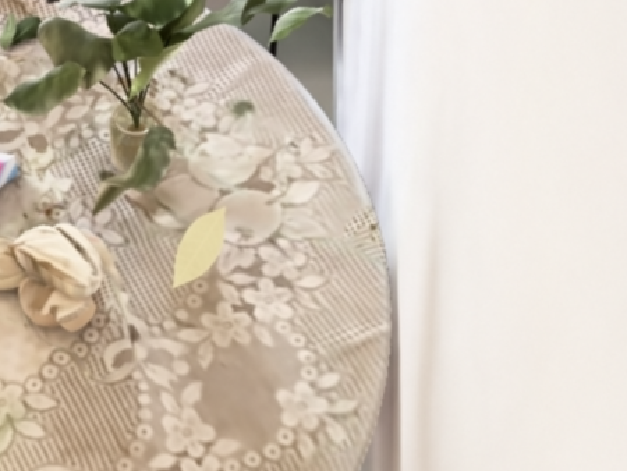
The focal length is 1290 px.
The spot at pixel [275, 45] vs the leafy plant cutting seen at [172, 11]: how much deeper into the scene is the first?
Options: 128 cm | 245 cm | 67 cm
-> 128 cm
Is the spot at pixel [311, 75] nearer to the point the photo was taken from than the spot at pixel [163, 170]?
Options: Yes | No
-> No
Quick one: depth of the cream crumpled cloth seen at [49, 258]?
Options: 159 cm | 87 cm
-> 159 cm
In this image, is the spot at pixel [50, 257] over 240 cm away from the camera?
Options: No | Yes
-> No
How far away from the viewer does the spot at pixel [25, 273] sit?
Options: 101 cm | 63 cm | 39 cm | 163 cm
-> 163 cm
